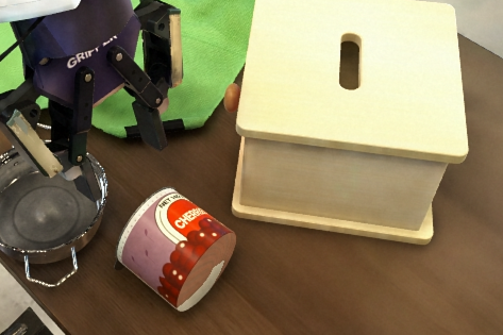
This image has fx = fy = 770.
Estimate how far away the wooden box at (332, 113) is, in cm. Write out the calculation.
Physical size ≈ 17.5 cm
Edges: (224, 103), (465, 127)
Size in the image = √((465 - 224)² + (127 - 103)²) = 242 px
Depth = focal length × physical size / size in the image = 770 × 17.5 / 242 = 55.7 cm
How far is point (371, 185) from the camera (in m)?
0.54
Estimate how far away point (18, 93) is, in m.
0.46
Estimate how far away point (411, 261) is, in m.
0.56
